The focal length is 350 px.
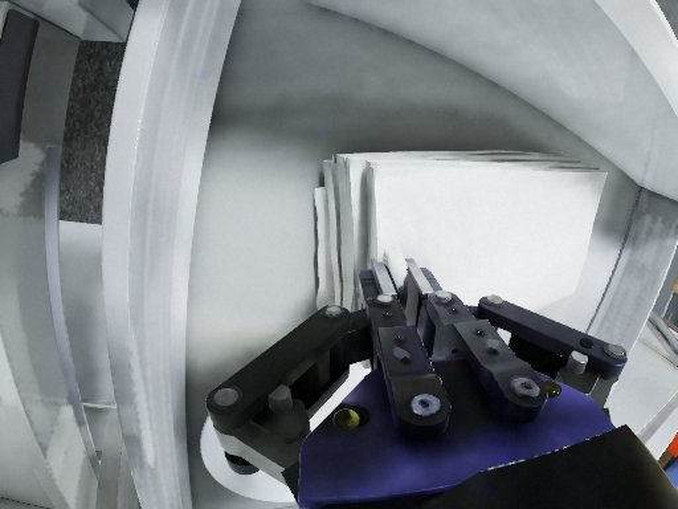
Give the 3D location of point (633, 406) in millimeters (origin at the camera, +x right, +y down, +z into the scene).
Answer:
(517, 266, 425)

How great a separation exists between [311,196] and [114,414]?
0.281 m

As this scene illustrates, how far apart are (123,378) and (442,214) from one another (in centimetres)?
15.9

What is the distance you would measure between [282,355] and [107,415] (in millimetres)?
299

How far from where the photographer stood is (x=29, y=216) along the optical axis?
4.86 inches

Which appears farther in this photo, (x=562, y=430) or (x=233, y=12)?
(x=233, y=12)

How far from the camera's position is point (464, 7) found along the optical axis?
0.114m

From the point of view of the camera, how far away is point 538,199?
0.179m

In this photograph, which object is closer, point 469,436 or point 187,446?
point 469,436

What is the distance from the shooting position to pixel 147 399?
0.139m

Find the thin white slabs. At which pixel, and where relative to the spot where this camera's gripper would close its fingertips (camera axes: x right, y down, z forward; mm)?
(333, 261), offset (-28, -7, 36)

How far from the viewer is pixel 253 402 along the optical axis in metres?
0.077

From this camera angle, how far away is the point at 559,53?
121 millimetres

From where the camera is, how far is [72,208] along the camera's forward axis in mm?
707

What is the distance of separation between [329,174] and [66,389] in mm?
224

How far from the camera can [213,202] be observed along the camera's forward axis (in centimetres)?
17.5

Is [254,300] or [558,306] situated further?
[558,306]

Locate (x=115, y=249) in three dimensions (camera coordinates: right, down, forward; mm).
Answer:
(-75, -2, 102)
